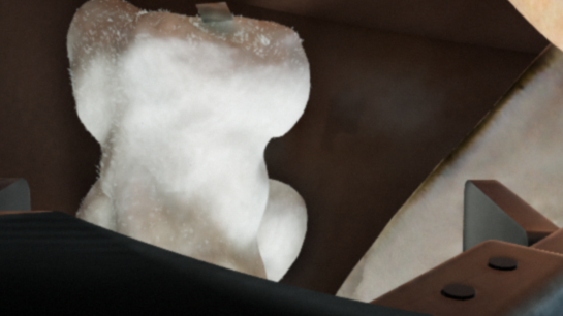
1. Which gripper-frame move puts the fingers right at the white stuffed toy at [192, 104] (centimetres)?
left by 3.1 centimetres, up by 0.9 centimetres and forward by 11.7 centimetres
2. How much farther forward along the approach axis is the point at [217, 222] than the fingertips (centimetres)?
about 11.9 centimetres
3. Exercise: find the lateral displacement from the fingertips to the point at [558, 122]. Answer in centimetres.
right by 9.0 centimetres
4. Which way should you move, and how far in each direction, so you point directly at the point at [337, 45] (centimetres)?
right by 3.0 centimetres and up by 2.7 centimetres
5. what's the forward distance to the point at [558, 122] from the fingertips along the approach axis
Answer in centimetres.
about 6.2 centimetres
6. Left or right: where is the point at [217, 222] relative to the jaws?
left
